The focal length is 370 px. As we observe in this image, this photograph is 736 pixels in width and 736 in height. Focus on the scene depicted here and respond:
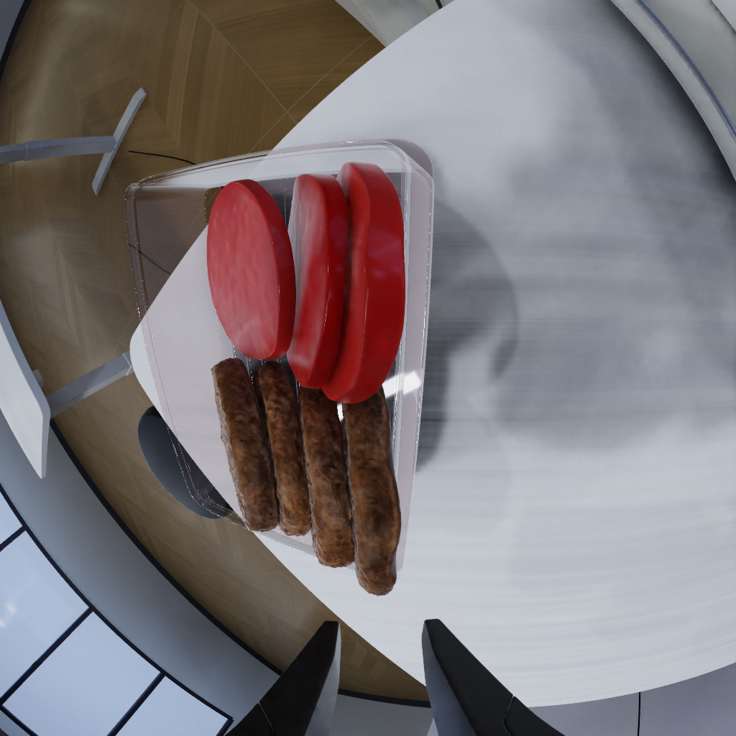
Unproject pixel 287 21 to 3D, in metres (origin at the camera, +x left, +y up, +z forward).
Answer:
(0.249, 1.067, 0.769)

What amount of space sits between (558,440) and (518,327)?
0.197 feet

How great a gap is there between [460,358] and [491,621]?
0.226 m

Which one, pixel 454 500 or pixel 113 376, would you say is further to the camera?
pixel 113 376

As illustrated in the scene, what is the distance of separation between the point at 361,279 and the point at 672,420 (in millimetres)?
157

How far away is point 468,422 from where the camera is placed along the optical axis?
174mm

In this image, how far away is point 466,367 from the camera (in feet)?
0.535

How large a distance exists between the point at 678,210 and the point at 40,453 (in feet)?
3.511

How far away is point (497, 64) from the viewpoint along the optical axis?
0.104 meters

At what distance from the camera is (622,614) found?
187 mm

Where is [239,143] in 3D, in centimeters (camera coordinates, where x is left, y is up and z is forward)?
(41.7, 73.1, 100.4)

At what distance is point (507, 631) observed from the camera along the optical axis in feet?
0.773

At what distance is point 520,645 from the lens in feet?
0.785

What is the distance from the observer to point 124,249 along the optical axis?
1404 mm

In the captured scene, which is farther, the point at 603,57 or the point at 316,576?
the point at 316,576

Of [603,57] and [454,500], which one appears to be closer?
[603,57]

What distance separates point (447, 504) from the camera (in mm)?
200

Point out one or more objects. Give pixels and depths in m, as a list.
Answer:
- tomato slice (250, 247): 0.139 m
